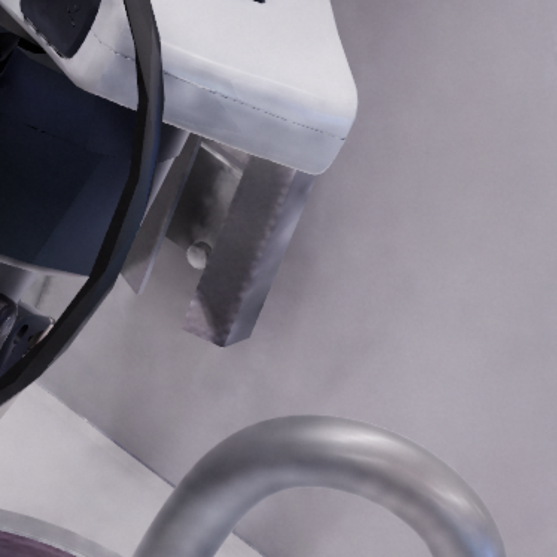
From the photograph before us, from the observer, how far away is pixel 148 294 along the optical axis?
3.948 feet

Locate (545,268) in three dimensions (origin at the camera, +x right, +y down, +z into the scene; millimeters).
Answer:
(79, -3, 1114)

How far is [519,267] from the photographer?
1120 mm

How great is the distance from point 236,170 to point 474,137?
0.286ft

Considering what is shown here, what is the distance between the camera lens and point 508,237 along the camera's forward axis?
111.8 centimetres

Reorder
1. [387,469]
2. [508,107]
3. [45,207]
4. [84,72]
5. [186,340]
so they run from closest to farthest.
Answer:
[84,72], [45,207], [387,469], [508,107], [186,340]

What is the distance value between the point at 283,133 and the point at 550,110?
30.8 centimetres

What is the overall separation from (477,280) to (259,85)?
0.346 metres

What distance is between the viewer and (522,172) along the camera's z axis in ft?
3.637

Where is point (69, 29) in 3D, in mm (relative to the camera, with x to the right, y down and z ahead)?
(-44, -52, 791)

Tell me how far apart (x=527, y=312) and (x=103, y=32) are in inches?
14.40

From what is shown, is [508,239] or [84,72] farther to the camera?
[508,239]

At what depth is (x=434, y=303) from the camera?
3.744 ft

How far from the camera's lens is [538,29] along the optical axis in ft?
3.576

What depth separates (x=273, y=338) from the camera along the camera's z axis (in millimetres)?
1180

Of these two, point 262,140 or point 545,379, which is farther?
point 545,379

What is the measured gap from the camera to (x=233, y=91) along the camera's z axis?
31.06 inches

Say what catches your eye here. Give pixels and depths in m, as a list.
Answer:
- toy tap spout (462, 550): 0.993 m
